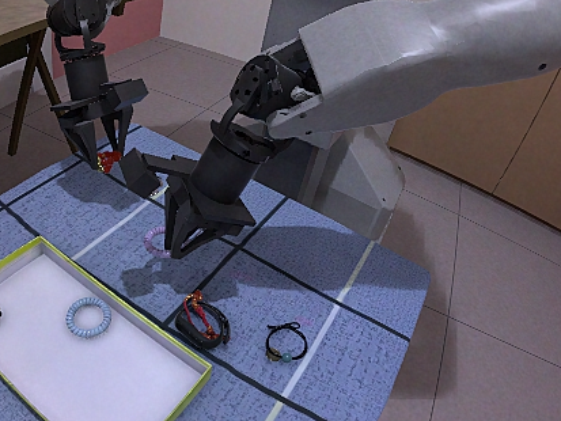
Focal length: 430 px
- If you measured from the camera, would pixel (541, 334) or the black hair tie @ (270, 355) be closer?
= black hair tie @ (270, 355)
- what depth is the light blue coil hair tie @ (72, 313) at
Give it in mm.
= 444
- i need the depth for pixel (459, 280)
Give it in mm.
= 1390
